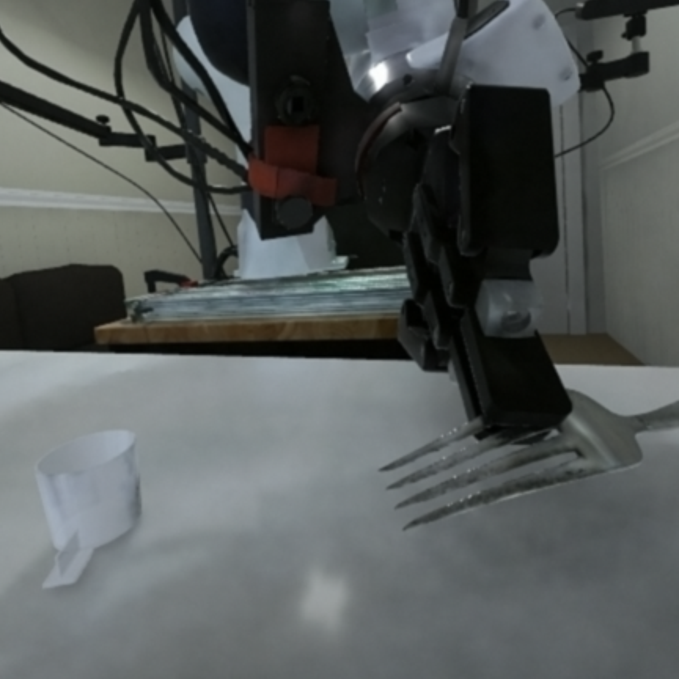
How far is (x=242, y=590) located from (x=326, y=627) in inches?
1.11

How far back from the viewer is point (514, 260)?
0.433ft

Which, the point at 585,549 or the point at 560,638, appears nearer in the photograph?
the point at 560,638

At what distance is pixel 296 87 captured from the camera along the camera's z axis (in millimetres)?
184

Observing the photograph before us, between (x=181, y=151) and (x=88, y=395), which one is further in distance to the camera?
(x=181, y=151)

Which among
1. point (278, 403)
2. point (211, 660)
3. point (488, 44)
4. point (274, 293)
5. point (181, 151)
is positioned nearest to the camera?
point (211, 660)

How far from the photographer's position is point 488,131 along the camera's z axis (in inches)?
5.05

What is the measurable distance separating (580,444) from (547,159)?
0.084 m

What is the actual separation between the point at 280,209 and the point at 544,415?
0.570 ft

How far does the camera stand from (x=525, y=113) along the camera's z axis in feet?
0.425

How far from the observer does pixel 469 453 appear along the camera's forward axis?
11.9 centimetres

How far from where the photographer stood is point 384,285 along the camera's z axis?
55.2 centimetres

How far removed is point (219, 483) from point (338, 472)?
0.052 m

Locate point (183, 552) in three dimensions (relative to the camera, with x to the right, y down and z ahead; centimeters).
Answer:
(-5.3, 7.0, 15.2)

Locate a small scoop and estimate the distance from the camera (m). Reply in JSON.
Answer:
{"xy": [109, 480], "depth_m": 0.152}

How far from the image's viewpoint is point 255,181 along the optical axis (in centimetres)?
22.9

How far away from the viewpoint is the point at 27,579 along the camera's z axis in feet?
0.473

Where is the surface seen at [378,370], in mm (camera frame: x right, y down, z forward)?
(28, 20, 324)
